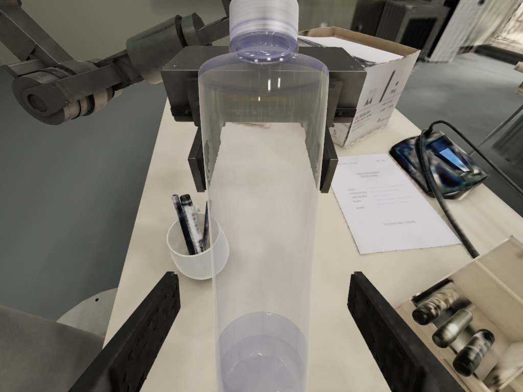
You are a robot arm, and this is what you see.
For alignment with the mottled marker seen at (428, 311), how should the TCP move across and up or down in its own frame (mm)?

right 215 millimeters, down 131 millimeters

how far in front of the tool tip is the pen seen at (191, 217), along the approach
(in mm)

approximately 223 millimeters

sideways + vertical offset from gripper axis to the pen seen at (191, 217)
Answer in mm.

left 114 millimeters, down 34 millimeters

